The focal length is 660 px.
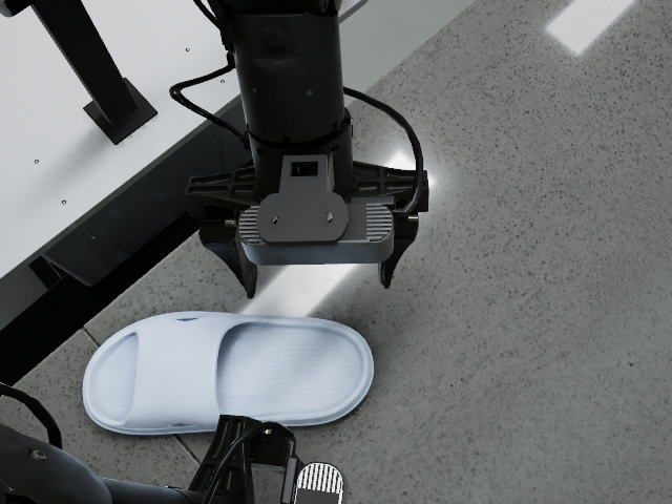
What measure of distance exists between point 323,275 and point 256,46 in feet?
0.96

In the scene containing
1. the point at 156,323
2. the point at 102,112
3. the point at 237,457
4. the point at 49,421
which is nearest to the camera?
the point at 49,421

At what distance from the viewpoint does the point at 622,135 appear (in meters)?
0.64

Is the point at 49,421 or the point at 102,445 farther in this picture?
the point at 102,445

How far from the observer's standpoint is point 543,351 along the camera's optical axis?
22.72 inches

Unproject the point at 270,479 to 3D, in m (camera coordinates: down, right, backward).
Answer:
(0.187, -0.054, -0.542)

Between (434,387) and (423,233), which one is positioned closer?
(434,387)

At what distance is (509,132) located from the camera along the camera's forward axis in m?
0.63

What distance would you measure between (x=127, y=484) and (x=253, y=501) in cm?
9.1

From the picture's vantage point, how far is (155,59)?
75.6 centimetres

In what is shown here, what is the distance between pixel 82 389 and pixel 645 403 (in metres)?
0.48

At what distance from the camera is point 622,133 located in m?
0.64

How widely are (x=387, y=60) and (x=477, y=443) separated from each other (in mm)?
1237

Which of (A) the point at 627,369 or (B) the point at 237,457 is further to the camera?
(A) the point at 627,369

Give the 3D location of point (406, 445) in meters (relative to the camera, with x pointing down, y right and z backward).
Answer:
(0.163, 0.060, -0.552)

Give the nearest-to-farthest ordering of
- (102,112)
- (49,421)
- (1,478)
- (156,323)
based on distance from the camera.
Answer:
(1,478) → (49,421) → (156,323) → (102,112)

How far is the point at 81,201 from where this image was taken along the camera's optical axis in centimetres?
70.8

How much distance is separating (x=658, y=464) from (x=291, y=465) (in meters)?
0.37

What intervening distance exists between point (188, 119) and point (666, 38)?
50.9 centimetres

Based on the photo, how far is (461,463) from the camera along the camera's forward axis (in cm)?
55.0

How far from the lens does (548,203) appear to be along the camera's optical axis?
2.016ft

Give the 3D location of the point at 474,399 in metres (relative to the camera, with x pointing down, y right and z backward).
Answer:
(0.126, 0.118, -0.564)

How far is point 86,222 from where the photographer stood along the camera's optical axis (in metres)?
0.99
